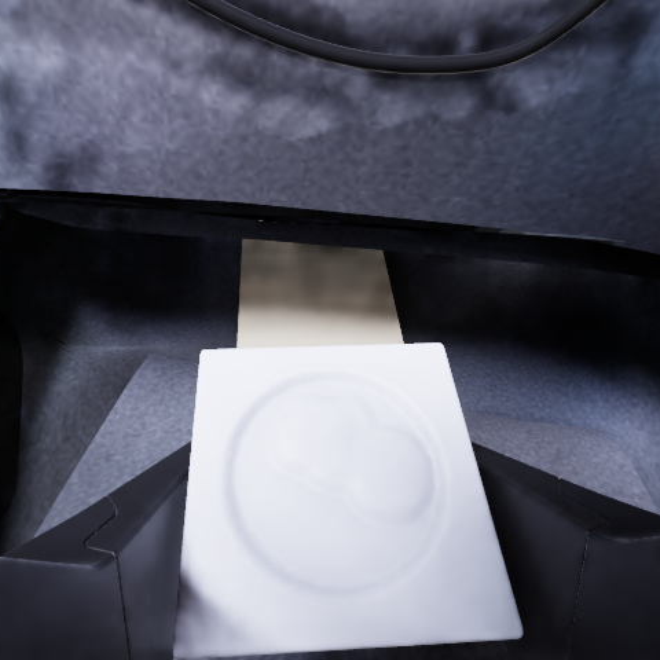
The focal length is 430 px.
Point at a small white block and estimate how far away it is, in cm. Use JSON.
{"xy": [290, 554], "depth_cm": 7.1}
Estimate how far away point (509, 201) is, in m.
0.130
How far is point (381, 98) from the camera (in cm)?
11.3
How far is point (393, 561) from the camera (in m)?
0.071
